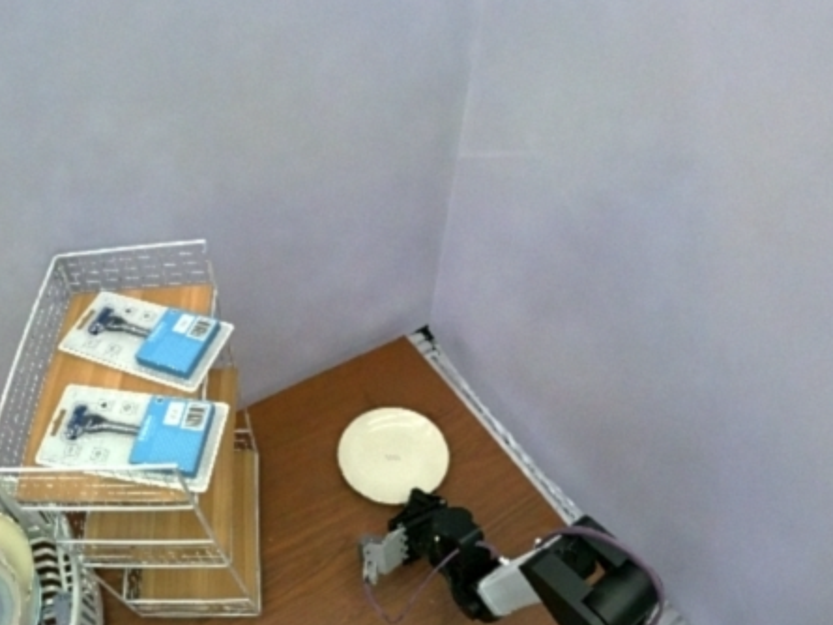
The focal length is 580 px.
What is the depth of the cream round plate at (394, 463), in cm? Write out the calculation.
True size ≈ 19.7 cm
Opposite edges: (338, 455), (449, 455)
Apparent size = 449 - 338 = 111 px
Distance = focal length × true size / apparent size = 580 × 19.7 / 111 = 102.9 cm
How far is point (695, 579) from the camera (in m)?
0.787
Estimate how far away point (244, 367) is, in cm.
100.2
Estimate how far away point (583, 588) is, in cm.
49.2
